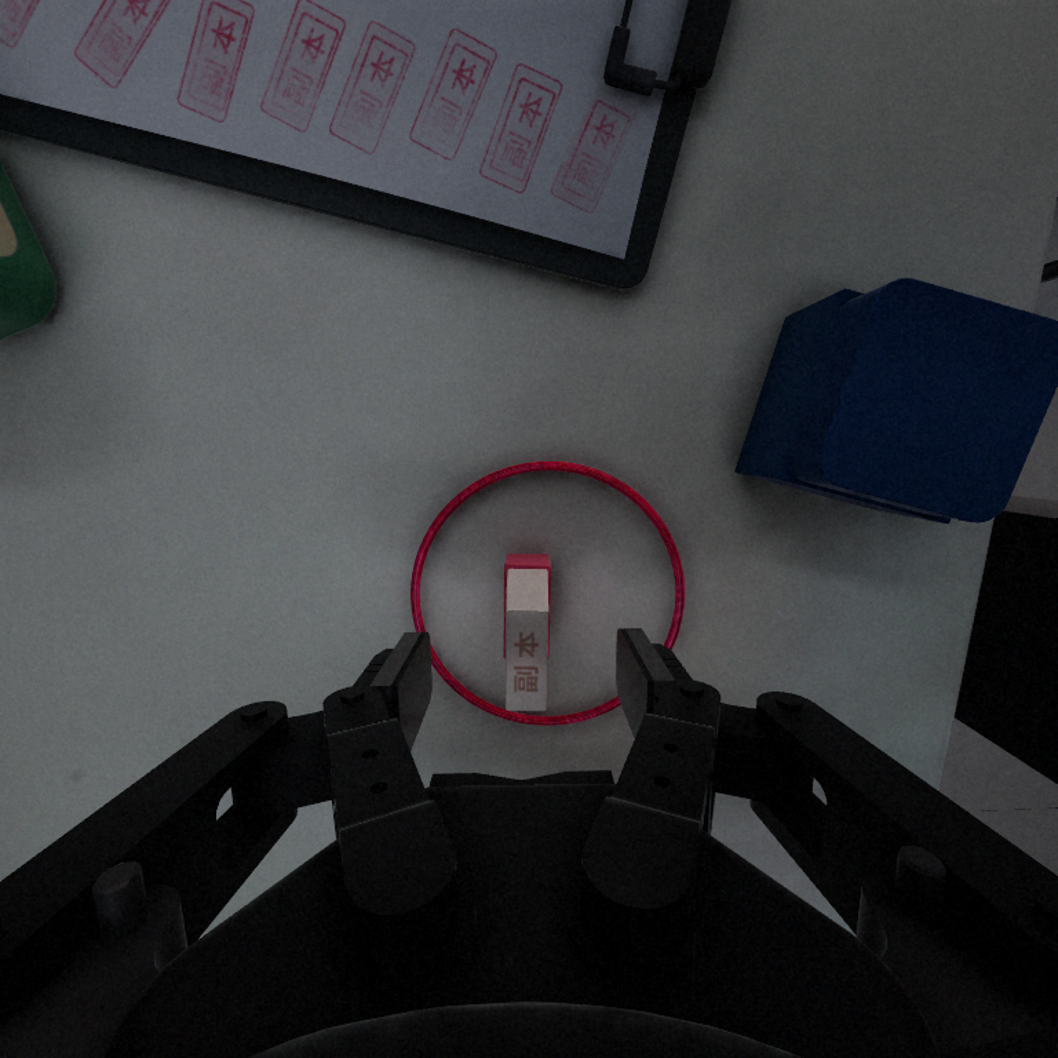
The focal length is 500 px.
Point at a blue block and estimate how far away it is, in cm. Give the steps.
Pixel: (871, 423)
Edge pixels: (872, 509), (937, 285)
Size in pixels = √((937 − 872)² + (509 − 285)²) = 233 px
Physical size ≈ 6.8 cm
Distance from the camera = focal length × physical size ÷ size in pixels = 500 × 6.8 ÷ 233 = 14.6 cm
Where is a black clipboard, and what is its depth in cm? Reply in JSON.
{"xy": [215, 171], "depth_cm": 18.3}
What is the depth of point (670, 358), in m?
0.198
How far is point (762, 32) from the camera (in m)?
0.179
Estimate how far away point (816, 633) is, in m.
0.218
